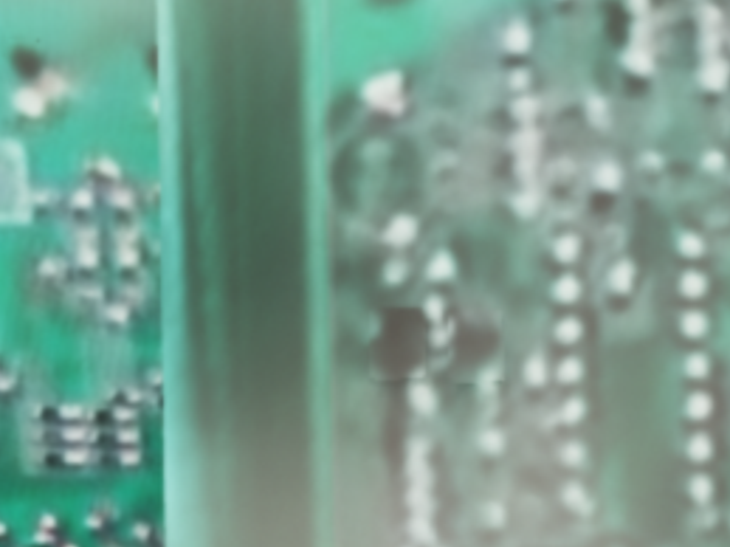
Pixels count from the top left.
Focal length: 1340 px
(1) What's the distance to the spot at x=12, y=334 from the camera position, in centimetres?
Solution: That's 17.3 centimetres.
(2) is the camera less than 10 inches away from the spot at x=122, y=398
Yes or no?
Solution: yes
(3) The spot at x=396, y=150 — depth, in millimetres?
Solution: Depth: 101 millimetres.
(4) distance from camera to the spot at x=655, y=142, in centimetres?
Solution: The spot at x=655, y=142 sits about 9.8 centimetres away.
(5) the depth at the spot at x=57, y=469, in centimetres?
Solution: Estimated at 17.6 centimetres.
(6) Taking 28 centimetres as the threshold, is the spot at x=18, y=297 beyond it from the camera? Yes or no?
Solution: no
